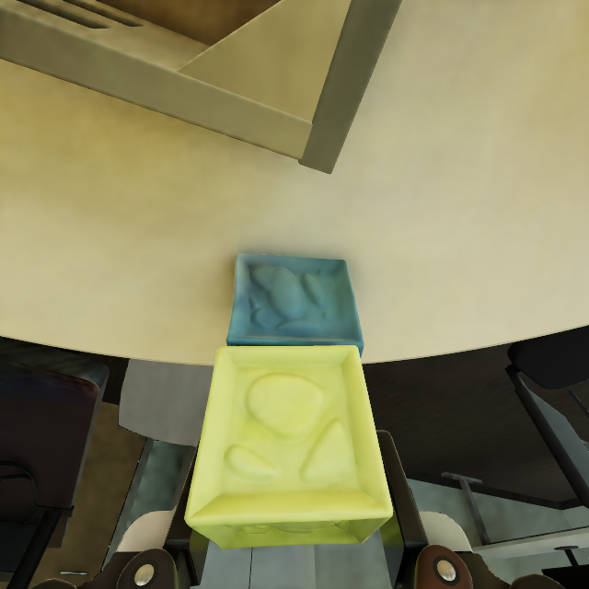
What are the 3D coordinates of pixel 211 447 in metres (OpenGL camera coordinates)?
(-0.025, -0.045, -0.089)

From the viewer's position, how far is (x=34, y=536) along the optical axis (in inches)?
23.89

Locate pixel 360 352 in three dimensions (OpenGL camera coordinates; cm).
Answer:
(2.6, -2.3, -11.8)

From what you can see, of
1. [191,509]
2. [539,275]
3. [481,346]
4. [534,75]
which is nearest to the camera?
[191,509]

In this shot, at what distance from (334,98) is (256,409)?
8.8 centimetres

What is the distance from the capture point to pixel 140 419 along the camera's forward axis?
3.085 feet

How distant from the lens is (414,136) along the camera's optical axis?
0.117 metres

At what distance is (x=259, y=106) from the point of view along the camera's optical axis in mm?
63

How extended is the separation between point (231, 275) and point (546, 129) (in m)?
0.150

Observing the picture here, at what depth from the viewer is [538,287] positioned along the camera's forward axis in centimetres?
17.1

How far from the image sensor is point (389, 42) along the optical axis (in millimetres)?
98

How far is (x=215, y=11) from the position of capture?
3.50 inches

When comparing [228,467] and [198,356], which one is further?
[198,356]

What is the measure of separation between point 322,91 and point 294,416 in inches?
3.42

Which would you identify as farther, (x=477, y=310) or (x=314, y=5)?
(x=477, y=310)

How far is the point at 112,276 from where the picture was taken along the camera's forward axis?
16.4 cm

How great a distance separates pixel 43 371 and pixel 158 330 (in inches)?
6.93

